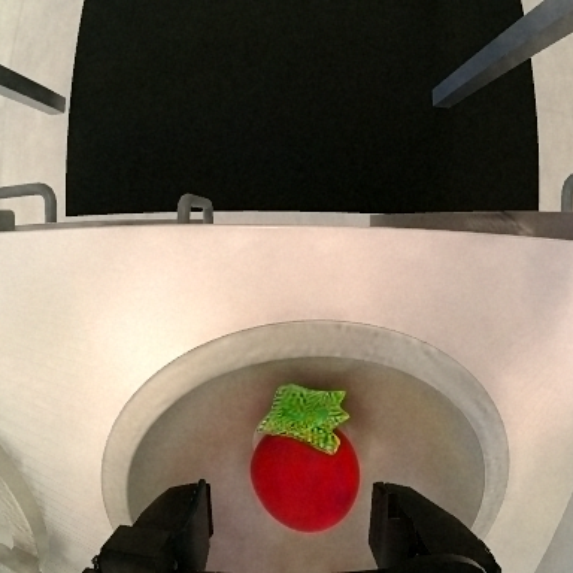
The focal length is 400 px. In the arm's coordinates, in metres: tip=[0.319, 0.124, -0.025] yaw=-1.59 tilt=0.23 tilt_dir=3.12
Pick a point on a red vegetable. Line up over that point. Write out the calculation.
Red vegetable: pixel (296, 484)
Where the gripper would land: (290, 465)
Error right in the image ≈ 0.002 m
Error up in the image ≈ -0.006 m
Image right, in the arm's axes = (cos(yaw), sin(yaw)) = (cos(-1.59), sin(-1.59)) = (-0.019, -1.000)
Image up, in the arm's axes = (-sin(yaw), cos(yaw)) = (1.000, -0.019)
Move = error right × image right + error up × image up = 0.002 × (-0.019, -1.000) + (-0.006) × (1.000, -0.019) = (-0.006, -0.002) m
Target = tip + move = (0.319, 0.124) + (-0.006, -0.002) = (0.313, 0.122) m
Distance to move = √((-0.006)² + (-0.002)²) = 0.006 m
Lined up before moving (within 0.02 m)? 0.006 < 0.02, so yes
